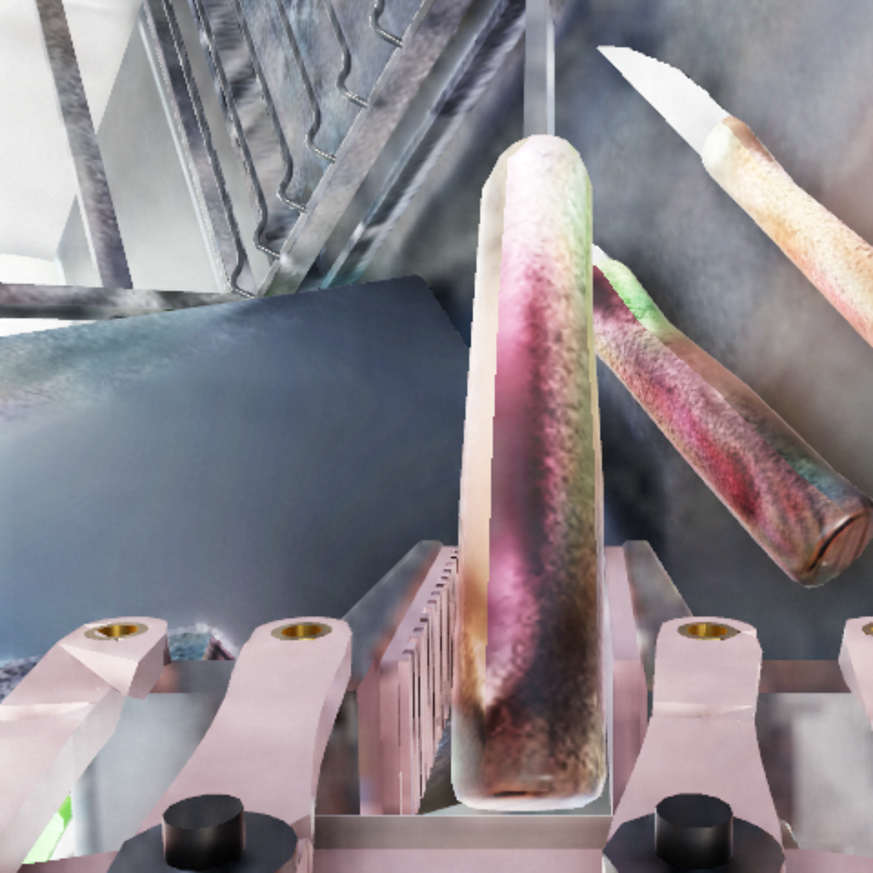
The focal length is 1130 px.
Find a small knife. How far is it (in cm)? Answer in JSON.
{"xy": [533, 302], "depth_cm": 17.7}
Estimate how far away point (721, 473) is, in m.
0.27
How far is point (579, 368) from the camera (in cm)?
17.5
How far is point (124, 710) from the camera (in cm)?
10.8
